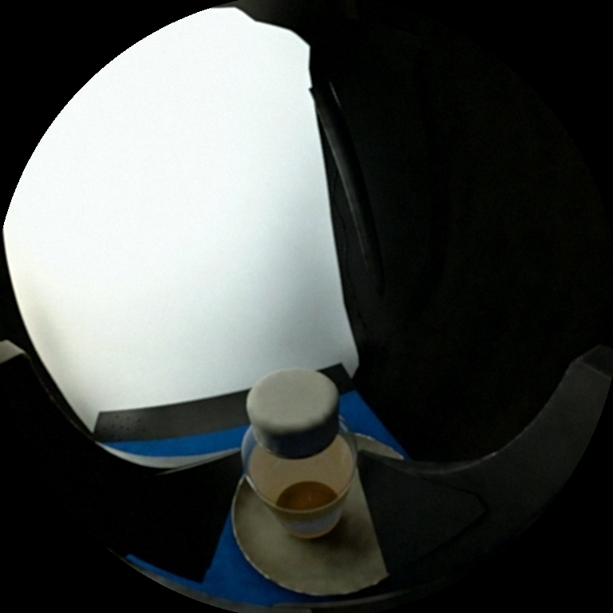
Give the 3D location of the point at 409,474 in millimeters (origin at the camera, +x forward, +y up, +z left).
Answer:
(44, -48, -30)

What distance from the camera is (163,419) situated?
26.2 centimetres

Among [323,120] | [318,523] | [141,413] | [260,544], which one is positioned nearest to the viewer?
[318,523]

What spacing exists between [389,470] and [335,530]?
0.190 metres

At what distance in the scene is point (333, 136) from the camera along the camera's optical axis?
0.629ft

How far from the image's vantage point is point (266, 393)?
0.276 ft

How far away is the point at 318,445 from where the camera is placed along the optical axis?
2.86 inches

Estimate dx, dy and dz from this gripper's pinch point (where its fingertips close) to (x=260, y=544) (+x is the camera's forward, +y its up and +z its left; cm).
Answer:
(1.9, -15.5, 4.1)

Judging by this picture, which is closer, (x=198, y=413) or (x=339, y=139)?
(x=339, y=139)

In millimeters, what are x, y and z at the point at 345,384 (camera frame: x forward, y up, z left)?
(341, -130, -65)

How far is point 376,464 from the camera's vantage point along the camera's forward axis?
69 mm

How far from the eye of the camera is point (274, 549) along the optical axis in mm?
114

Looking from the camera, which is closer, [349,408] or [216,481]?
[216,481]

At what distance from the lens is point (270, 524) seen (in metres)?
0.143

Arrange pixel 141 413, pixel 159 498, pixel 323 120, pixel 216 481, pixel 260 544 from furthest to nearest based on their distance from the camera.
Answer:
pixel 141 413
pixel 323 120
pixel 260 544
pixel 216 481
pixel 159 498

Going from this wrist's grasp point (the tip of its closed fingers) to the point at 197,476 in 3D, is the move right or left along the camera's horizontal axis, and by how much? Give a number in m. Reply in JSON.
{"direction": "left", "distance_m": 0.032}

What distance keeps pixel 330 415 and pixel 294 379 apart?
0.083 ft

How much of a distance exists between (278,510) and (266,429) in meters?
0.068

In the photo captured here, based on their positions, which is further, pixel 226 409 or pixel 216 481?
pixel 226 409

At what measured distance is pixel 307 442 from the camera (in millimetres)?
69

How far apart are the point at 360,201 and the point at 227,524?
422mm

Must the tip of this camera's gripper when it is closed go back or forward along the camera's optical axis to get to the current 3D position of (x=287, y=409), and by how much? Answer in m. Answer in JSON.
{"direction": "back", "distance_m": 0.022}

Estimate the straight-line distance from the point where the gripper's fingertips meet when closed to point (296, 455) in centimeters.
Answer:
3.5

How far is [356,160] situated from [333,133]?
1.76 inches

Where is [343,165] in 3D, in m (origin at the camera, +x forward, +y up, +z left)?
(0.220, 0.170, -0.045)

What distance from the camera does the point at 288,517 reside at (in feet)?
0.277

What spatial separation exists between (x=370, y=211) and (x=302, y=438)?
0.286 metres
